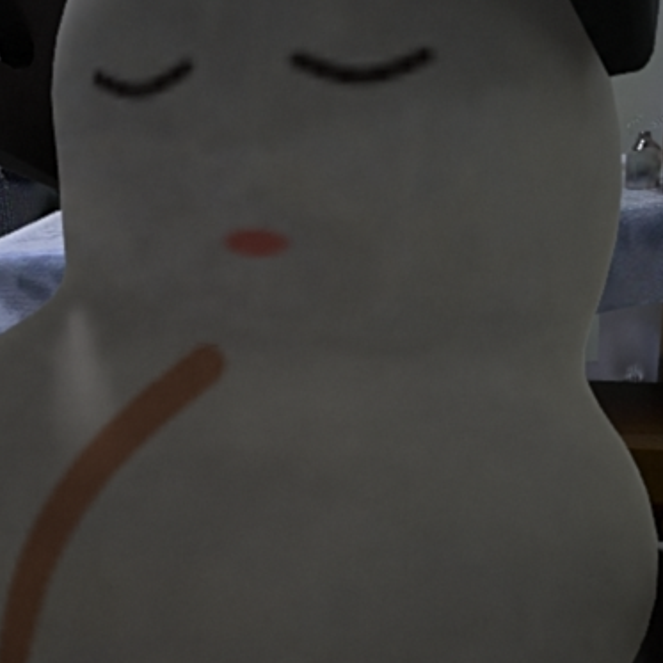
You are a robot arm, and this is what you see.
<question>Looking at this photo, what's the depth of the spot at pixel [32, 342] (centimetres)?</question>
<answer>~9.8cm.</answer>
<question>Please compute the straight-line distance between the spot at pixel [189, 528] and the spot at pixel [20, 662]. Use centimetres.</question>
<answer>~2.2cm.</answer>
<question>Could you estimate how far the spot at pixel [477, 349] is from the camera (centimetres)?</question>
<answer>~9.4cm.</answer>
